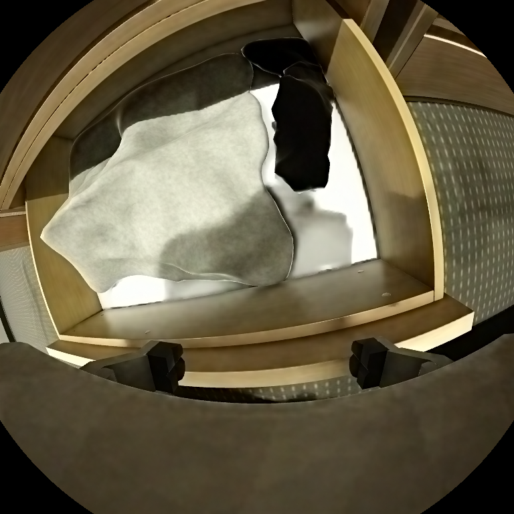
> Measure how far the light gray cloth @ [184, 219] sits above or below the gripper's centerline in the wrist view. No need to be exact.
9 cm up.
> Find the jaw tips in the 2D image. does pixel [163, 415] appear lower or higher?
Lower.
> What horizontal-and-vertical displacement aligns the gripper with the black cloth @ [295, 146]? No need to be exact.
4 cm right and 17 cm up.
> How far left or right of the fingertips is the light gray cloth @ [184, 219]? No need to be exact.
10 cm left.
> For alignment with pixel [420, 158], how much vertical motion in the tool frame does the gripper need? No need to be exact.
12 cm up.
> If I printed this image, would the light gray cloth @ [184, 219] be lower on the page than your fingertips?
No.
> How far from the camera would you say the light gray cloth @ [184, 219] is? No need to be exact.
26 cm.
